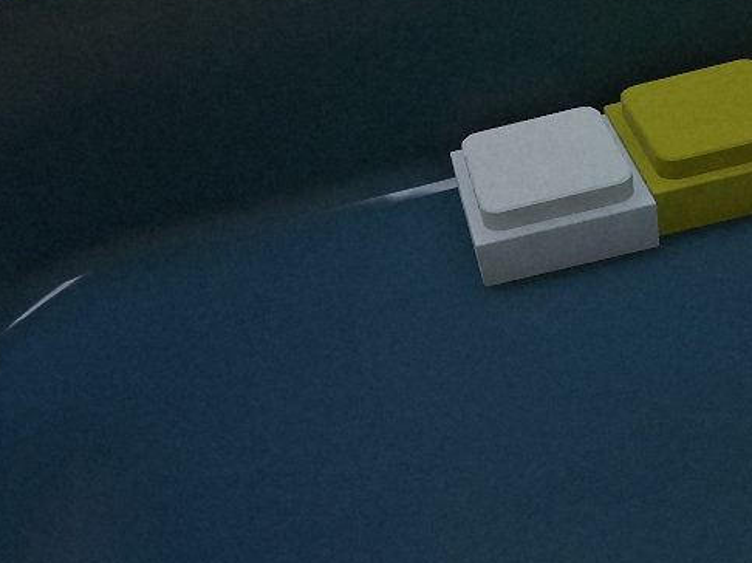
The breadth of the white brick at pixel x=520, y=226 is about 31 mm.
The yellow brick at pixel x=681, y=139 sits 161 mm from the camera.
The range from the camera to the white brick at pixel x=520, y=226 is 159 mm.
